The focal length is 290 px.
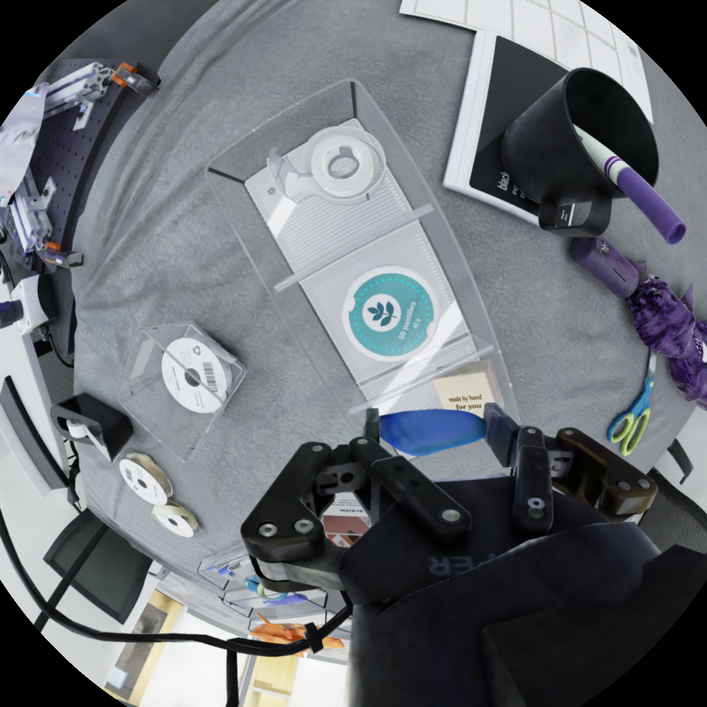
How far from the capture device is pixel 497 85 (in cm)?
14.9

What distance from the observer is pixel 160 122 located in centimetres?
18.3

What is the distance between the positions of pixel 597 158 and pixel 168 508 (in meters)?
0.615

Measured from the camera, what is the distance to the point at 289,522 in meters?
0.070

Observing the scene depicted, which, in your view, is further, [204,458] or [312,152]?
[204,458]

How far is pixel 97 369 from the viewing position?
0.975ft

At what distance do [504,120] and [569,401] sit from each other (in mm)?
288

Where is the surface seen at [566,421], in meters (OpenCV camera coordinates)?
(0.252, 0.081, 0.270)

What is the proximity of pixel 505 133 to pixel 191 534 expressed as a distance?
661mm

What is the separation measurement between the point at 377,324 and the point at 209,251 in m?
0.170

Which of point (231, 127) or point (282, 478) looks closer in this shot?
point (282, 478)

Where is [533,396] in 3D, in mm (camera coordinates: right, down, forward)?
(189, 46, 262)

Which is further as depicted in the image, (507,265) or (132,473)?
(132,473)

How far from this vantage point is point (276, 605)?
0.381m

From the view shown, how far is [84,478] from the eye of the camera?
16.41 inches

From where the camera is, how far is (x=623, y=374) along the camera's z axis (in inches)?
9.63

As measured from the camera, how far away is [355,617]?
44 millimetres

